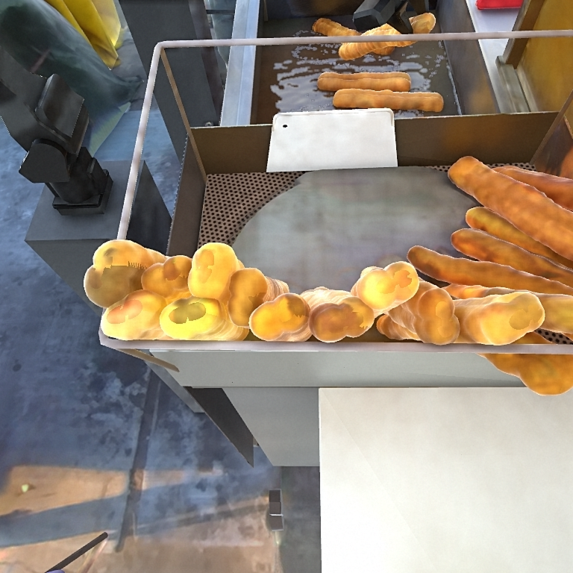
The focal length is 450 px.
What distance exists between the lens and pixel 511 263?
1.541 ft

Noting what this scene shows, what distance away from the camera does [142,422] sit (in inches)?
55.51

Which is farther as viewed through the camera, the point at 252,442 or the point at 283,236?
the point at 252,442

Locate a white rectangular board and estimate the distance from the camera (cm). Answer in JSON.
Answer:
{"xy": [373, 130], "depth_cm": 57.1}

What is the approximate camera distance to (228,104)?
751 mm

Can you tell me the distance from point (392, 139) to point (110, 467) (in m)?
1.246

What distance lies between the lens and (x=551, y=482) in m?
0.438

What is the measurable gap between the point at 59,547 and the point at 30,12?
5.698 ft

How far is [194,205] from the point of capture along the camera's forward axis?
593 mm

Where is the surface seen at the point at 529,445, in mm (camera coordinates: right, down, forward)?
(243, 160, 455)

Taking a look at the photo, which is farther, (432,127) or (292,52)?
(292,52)

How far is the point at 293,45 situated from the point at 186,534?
129.4 centimetres

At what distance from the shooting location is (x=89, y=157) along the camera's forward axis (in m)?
0.581

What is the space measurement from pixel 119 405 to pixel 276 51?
112.1cm

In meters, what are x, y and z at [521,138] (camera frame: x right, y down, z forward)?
(0.305, -0.192, 0.588)

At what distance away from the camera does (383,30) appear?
83.4 cm

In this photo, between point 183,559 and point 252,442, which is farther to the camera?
point 183,559

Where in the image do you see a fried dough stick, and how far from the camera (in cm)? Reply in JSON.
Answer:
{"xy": [401, 282], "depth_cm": 28.0}

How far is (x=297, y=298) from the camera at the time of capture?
289mm
